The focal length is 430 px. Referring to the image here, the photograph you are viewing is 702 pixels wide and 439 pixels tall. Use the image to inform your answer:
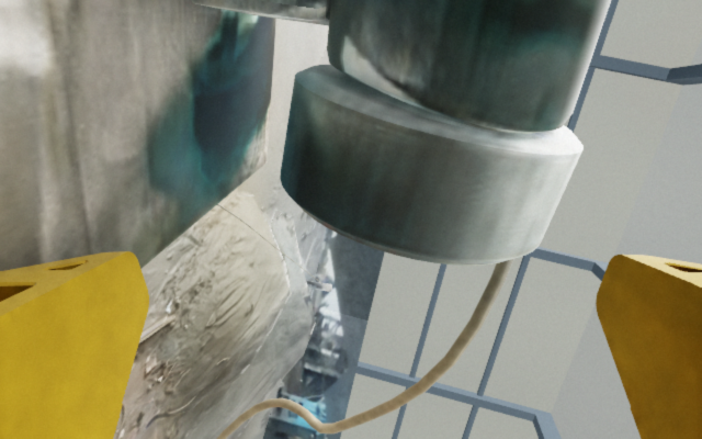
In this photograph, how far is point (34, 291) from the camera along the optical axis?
0.062 meters

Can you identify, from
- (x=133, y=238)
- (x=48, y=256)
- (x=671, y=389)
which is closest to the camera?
(x=671, y=389)

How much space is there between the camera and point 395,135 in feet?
0.319

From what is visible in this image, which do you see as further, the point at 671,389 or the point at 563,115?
the point at 563,115

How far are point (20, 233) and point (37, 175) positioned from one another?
12 millimetres

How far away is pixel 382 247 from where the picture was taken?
0.110m

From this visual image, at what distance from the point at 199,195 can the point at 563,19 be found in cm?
12.3

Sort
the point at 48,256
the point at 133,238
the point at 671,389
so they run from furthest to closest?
the point at 133,238, the point at 48,256, the point at 671,389

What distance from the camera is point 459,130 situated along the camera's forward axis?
0.318 ft

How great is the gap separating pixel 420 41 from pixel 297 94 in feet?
0.119

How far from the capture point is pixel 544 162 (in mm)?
104

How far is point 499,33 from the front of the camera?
0.284 feet

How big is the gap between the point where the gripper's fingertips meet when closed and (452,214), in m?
0.027

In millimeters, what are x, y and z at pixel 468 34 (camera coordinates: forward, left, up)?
(88, -24, 38)

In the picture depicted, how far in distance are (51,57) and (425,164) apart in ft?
0.254

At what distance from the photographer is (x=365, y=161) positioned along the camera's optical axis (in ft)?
0.334

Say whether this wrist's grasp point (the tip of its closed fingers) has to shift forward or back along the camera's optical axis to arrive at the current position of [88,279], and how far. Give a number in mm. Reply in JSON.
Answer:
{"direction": "back", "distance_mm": 20}

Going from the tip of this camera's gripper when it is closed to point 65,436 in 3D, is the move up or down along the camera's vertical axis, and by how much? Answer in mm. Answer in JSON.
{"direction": "down", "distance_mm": 19}

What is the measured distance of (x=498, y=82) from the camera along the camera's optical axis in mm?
90

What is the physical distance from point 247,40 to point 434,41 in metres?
0.099

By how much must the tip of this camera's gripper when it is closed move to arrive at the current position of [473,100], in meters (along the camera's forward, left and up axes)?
(0.001, -0.022, 0.039)

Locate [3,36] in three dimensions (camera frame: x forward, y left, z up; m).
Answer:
(0.072, 0.058, 0.030)

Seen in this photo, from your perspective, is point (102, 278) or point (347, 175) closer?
point (102, 278)

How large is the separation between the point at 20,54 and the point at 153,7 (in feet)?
0.134

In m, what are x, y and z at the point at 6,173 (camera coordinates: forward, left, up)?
(0.078, 0.062, 0.008)

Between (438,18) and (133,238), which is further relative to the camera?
(133,238)

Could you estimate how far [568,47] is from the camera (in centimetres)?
9.2
